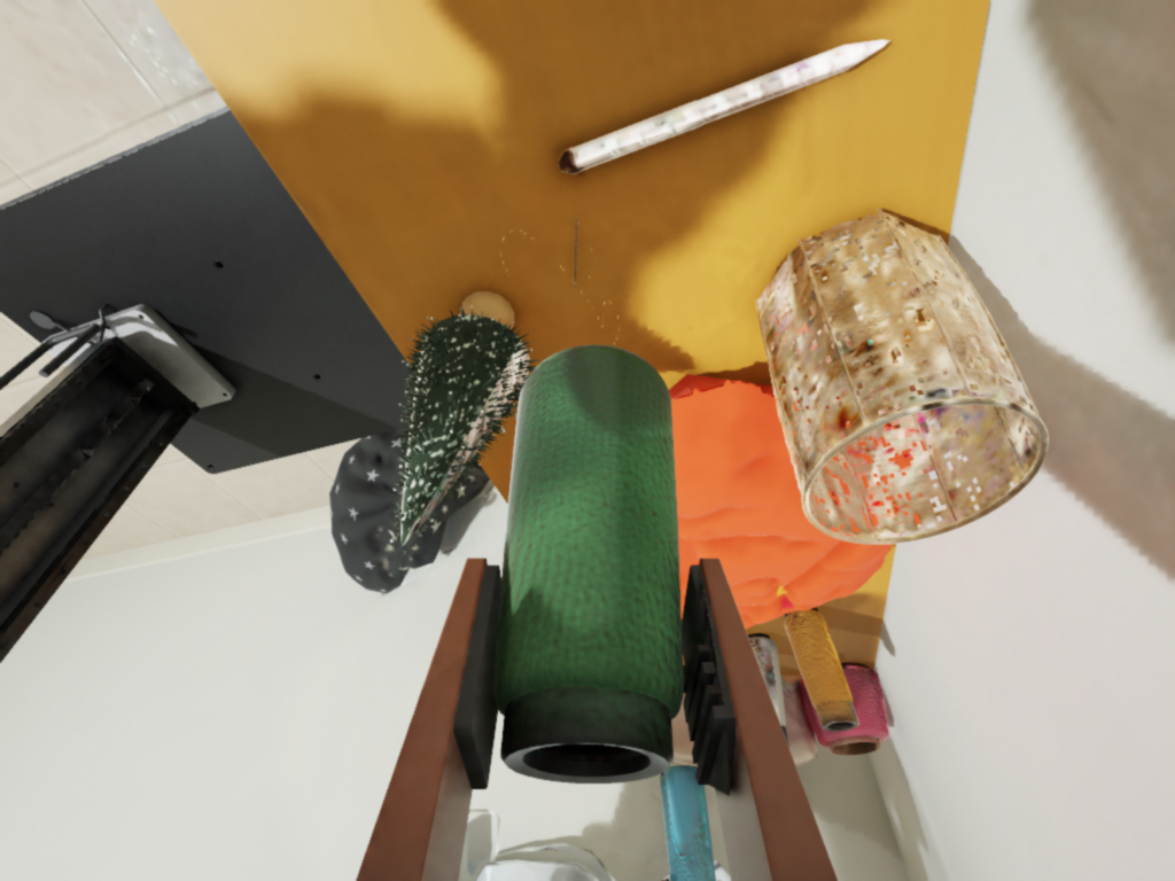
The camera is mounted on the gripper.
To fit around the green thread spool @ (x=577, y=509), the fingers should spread 39 mm.
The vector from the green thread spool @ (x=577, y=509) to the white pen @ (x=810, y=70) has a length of 205 mm.
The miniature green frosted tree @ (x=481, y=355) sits 234 mm from the camera.
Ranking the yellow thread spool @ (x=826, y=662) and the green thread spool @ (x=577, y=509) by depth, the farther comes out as the yellow thread spool.
